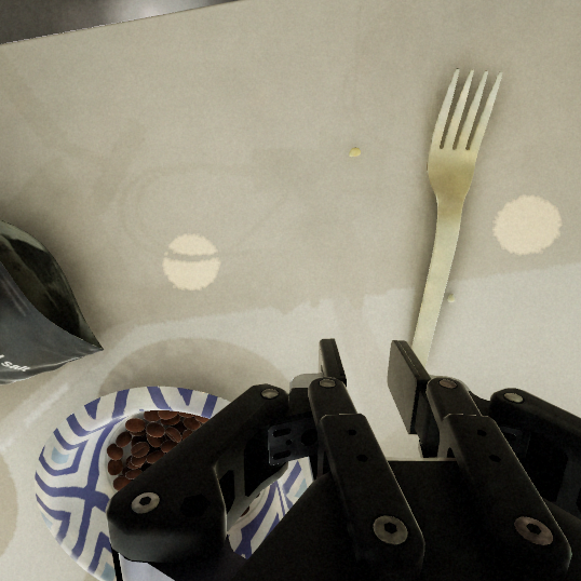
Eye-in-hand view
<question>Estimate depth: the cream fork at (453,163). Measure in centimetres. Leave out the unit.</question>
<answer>19.3</answer>
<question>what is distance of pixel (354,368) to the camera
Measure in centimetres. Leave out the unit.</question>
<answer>22.6</answer>
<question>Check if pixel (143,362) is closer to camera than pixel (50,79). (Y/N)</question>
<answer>N.</answer>
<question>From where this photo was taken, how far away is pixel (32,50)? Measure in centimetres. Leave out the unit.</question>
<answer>18.3</answer>
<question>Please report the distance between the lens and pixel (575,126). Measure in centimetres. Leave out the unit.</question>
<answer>19.0</answer>
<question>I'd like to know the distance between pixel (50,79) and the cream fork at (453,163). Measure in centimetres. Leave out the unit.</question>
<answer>19.3</answer>
